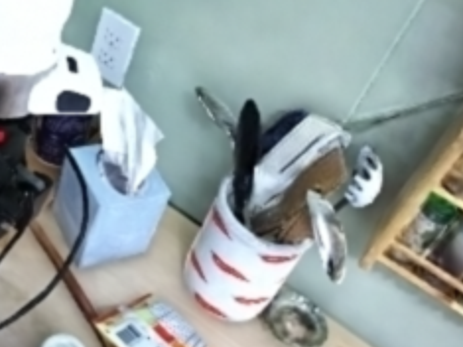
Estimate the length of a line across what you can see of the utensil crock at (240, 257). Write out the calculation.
True span ≈ 12.9 cm
Edge pixels: (201, 228), (279, 285)
Span in pixels = √((279 - 201)² + (285 - 228)²) = 97 px
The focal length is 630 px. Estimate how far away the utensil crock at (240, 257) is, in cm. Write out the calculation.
Distance from the camera = focal length · true span / span in pixels = 630 · 12.9 / 97 = 83.8 cm
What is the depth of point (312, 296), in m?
0.967
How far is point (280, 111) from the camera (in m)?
0.865
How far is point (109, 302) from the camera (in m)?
0.858
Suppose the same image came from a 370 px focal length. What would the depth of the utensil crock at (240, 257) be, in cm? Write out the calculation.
Distance from the camera = focal length · true span / span in pixels = 370 · 12.9 / 97 = 49.2 cm
